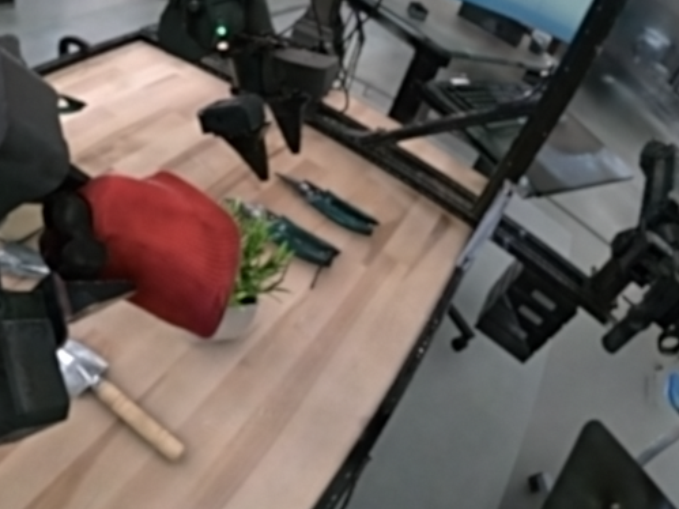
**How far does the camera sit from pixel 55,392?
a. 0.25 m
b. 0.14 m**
b

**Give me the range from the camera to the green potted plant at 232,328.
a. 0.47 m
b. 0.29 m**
a

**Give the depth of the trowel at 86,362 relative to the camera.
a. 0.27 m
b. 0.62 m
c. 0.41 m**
c

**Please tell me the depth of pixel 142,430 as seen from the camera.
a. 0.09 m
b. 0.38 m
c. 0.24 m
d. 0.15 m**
b

